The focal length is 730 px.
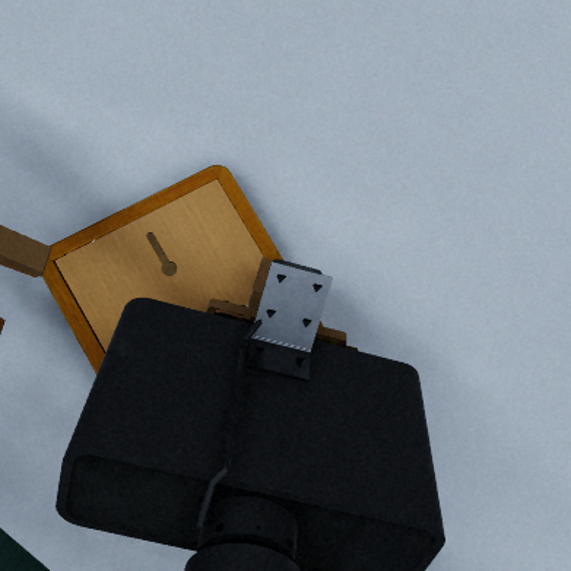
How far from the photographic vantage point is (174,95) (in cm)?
45.4

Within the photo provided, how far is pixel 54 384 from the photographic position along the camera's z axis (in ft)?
1.415

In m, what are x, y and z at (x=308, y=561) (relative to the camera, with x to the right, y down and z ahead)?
(0.009, 0.108, 0.288)

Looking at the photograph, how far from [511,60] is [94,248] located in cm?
27.9

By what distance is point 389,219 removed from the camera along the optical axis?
44.4 cm

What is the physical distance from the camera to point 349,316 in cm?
43.6

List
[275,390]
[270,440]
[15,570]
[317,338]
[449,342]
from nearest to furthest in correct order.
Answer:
[270,440]
[275,390]
[317,338]
[449,342]
[15,570]

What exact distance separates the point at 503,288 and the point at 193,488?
0.819ft

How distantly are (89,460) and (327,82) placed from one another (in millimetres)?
289

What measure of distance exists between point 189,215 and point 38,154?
4.36 inches

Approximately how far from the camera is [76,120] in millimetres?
452

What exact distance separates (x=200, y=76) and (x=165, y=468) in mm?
278

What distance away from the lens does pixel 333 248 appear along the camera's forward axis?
0.442 meters

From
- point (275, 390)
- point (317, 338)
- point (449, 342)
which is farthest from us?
point (449, 342)

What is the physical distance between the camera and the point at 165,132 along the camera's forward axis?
451 mm

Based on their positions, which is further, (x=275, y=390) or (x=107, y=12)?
(x=107, y=12)

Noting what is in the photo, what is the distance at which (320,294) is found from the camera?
31.3 cm

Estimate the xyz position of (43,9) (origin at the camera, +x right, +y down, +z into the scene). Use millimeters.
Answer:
(-154, -175, 461)

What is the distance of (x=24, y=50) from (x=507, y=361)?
1.159 feet

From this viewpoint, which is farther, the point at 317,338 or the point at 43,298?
the point at 43,298

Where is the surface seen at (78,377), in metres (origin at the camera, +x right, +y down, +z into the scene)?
(-0.122, 0.054, 0.432)

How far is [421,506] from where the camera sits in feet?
0.900

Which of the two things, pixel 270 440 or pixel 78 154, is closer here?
pixel 270 440
